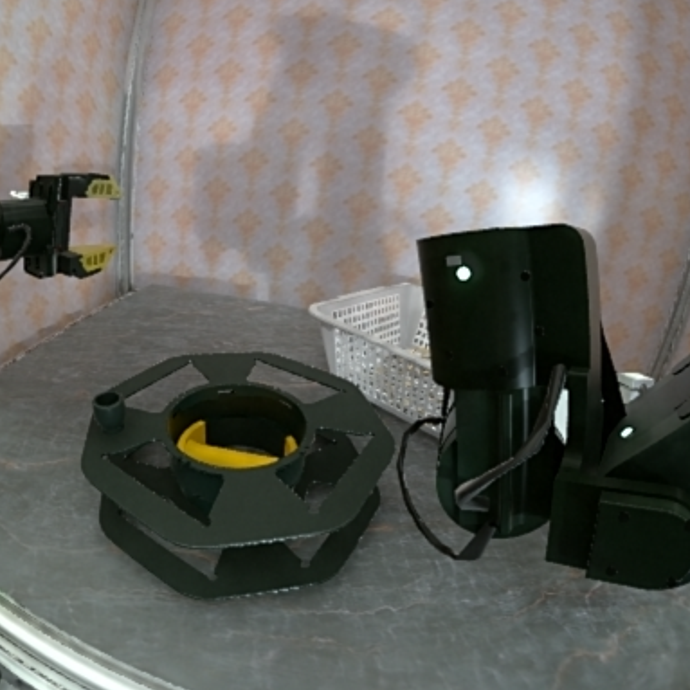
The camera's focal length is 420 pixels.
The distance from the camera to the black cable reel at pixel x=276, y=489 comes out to 0.27 meters.
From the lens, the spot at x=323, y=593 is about 0.27 meters away.
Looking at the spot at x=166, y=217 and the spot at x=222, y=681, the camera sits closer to the spot at x=222, y=681.
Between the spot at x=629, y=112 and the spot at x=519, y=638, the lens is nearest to the spot at x=519, y=638.
